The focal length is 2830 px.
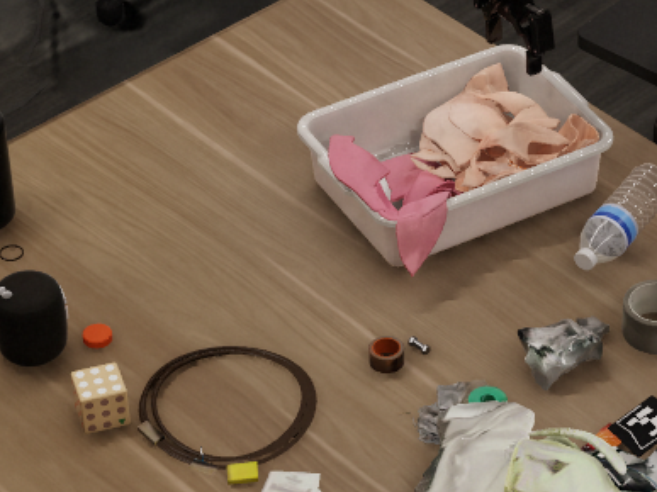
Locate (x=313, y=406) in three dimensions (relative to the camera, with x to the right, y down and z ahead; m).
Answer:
(-0.019, 0.197, 3.488)

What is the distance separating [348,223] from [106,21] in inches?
65.43

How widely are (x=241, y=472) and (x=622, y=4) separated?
1.039m

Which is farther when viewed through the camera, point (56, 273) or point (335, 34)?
point (335, 34)

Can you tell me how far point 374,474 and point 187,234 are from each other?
1.709 ft

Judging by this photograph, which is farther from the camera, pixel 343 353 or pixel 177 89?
pixel 177 89

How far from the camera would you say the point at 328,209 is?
378.6cm

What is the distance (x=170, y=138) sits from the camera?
391.9cm

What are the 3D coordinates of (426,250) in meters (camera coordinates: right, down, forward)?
(0.125, 0.005, 3.605)

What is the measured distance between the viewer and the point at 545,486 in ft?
10.498

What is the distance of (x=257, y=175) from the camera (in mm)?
3848

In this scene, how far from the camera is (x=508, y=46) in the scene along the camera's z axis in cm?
388.8

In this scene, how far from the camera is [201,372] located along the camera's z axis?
3.548 m

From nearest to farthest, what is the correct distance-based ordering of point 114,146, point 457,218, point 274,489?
1. point 274,489
2. point 457,218
3. point 114,146

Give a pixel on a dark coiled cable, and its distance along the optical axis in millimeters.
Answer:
[301,375], 3531 millimeters

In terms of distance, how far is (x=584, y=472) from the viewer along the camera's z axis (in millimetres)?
3207

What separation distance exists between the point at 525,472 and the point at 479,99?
0.802 meters

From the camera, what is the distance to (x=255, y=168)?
3.860 metres
